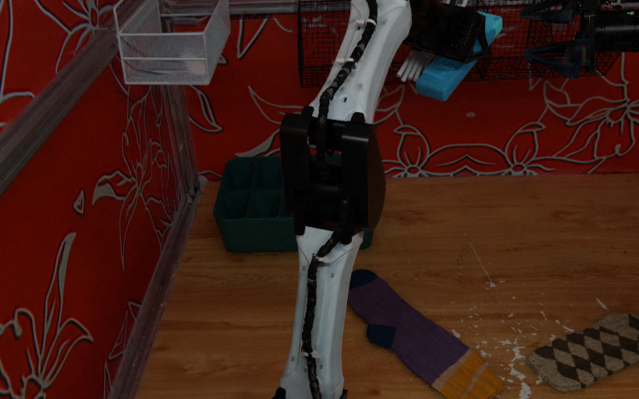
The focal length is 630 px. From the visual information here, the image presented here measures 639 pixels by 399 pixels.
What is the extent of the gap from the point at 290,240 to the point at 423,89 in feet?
1.326

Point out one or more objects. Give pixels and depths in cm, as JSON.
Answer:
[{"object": "black wire basket", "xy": [299, 12], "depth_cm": 115.9}, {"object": "white mesh basket", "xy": [179, 67], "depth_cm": 104.7}]

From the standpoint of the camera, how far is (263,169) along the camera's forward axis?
1.331 m

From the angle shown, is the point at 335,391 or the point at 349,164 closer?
the point at 349,164

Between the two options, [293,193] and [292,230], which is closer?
[293,193]

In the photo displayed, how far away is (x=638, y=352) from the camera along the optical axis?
3.071 ft

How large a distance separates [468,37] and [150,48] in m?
0.580

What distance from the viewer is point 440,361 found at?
0.936 metres

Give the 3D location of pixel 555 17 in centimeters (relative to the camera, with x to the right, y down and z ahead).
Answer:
(31.7, -24.5, 84.6)

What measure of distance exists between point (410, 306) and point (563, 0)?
518mm

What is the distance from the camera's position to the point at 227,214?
1248 millimetres

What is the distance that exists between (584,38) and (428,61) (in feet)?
0.705

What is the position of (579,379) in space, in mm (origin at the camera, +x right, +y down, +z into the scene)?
(371, 257, 898)

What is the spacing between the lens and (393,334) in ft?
3.225

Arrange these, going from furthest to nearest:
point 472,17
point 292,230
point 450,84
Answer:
point 292,230, point 450,84, point 472,17

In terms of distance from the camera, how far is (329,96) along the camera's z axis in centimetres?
60.8

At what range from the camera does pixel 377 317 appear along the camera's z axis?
1.016m

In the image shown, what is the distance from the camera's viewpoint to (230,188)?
130.7 centimetres
